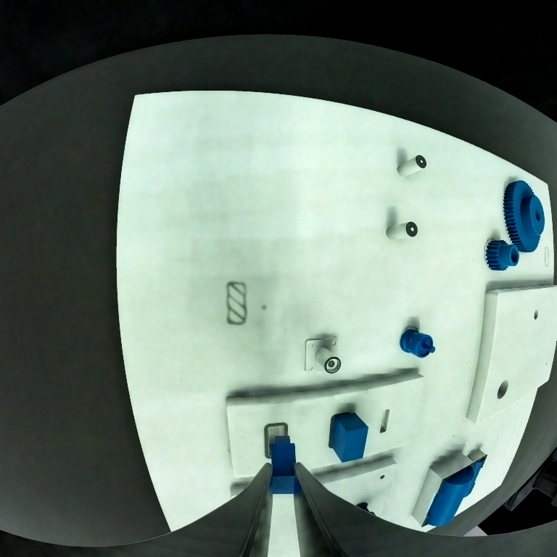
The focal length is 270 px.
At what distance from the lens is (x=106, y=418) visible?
0.12 meters

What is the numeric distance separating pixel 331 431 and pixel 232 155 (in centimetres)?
15.2

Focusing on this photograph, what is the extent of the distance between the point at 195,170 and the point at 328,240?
7.4 cm

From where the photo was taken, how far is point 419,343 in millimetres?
133

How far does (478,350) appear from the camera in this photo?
0.16 meters

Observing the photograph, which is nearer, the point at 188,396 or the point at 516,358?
the point at 188,396

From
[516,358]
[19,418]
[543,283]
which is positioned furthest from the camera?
[543,283]

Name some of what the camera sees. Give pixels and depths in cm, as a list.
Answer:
- small blue stepped cylinder (421,346): 13.3 cm
- blue rectangular block (344,444): 11.5 cm
- large blue cylinder (439,505): 13.9 cm

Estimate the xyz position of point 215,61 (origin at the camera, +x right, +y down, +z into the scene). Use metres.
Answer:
(-0.038, -0.130, 0.123)

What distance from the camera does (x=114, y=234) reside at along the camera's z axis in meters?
0.12

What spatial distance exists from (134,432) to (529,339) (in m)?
0.31

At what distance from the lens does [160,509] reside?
128 mm

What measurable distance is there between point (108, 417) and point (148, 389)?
0.04 m

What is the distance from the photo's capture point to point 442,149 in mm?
147

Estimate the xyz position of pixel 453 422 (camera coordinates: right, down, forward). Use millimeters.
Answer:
(137, 113, 162)

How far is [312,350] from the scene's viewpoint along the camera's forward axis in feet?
0.44

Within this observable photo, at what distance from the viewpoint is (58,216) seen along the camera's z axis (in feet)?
0.37
